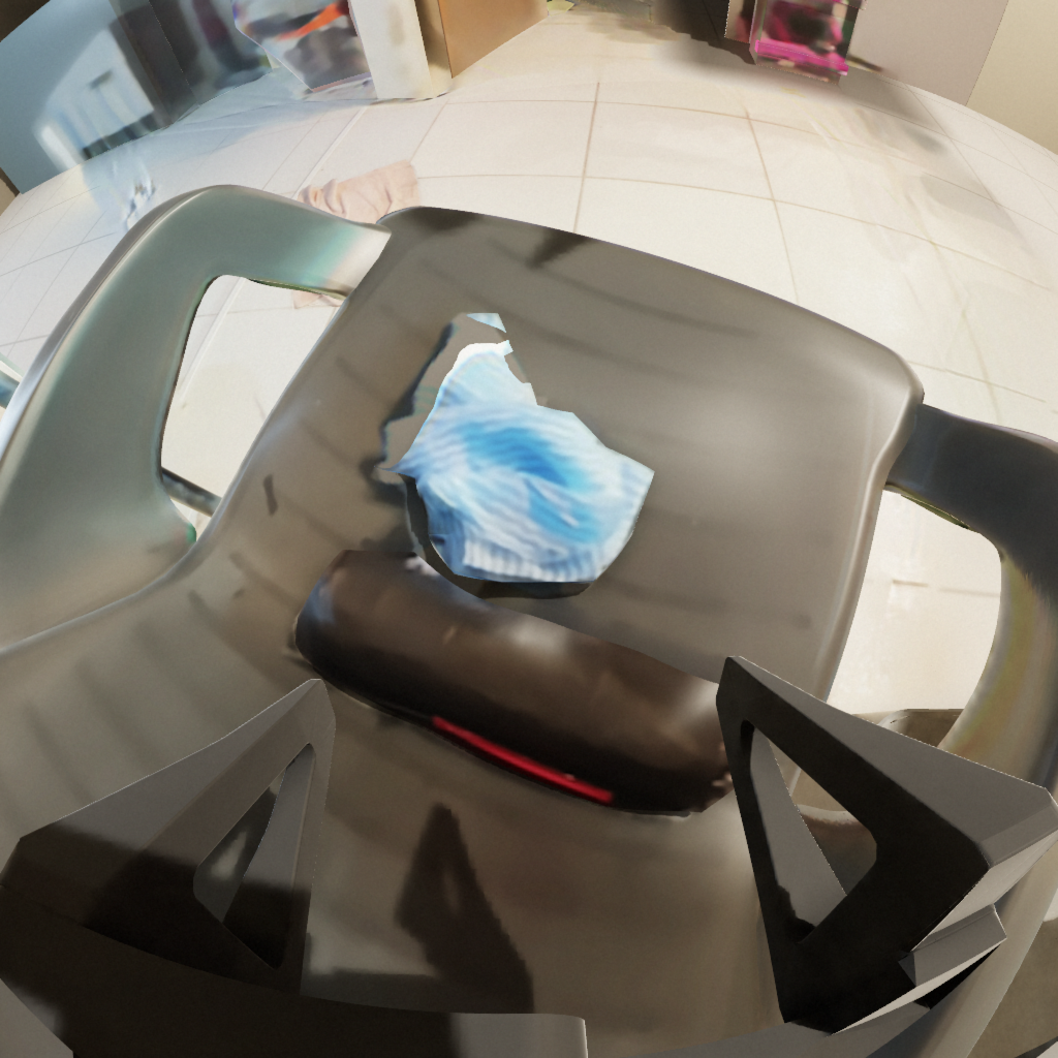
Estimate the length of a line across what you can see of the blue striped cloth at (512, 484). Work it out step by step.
Actual size ≈ 13.0 cm
Edge pixels: (430, 411), (606, 568)
Apparent size = √((606 - 430)² + (568 - 411)²) = 236 px
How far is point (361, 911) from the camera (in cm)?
17.2
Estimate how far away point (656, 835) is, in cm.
23.1
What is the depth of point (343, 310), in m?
0.345
